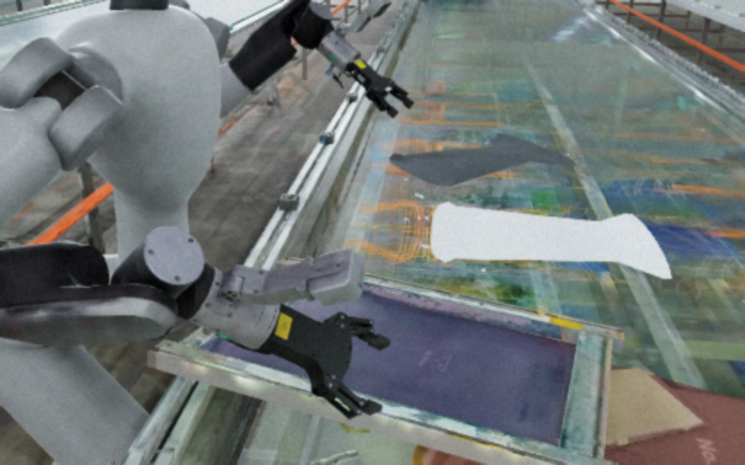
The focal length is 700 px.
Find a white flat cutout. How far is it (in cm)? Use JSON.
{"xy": [451, 240], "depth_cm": 144.4}
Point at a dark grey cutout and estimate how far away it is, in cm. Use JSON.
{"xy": [438, 167], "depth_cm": 186.1}
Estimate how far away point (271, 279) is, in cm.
63.6
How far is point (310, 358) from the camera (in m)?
0.70
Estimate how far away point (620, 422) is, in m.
0.93
